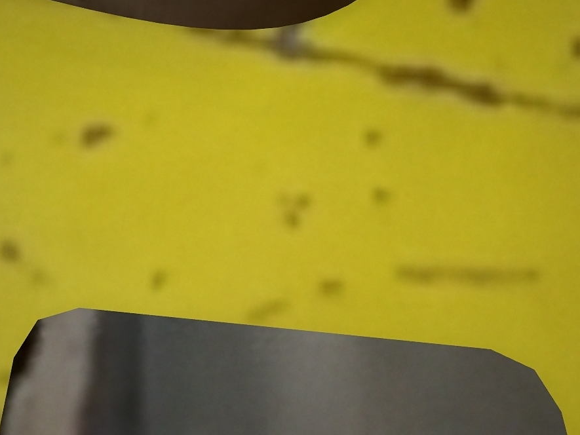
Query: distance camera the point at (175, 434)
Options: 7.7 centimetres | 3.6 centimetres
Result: 7.7 centimetres
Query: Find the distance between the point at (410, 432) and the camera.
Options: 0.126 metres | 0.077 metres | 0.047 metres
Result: 0.077 metres
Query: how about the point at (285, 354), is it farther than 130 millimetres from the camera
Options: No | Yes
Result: No
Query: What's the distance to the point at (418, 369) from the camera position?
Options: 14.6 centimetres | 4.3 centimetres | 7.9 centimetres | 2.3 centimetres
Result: 7.9 centimetres
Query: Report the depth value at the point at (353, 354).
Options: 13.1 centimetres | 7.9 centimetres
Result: 7.9 centimetres
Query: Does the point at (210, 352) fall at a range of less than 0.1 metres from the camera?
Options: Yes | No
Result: Yes
